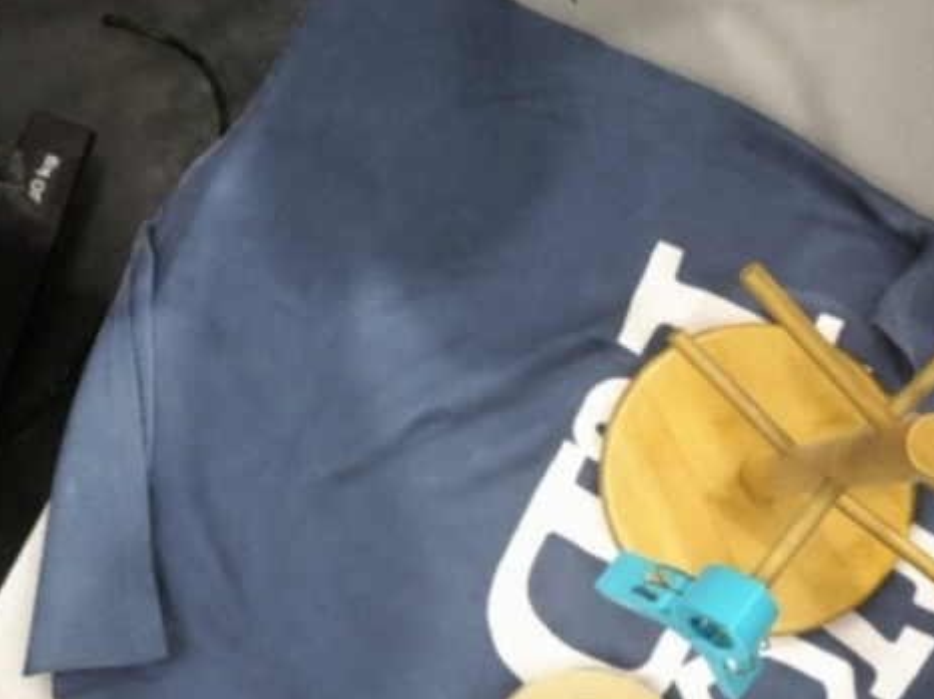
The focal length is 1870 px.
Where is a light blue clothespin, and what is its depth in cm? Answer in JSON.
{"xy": [752, 619], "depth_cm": 72.8}
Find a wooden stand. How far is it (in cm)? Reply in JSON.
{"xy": [726, 461], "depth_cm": 98.5}
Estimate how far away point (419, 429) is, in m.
1.01
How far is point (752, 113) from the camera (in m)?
1.02
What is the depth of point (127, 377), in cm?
101.3
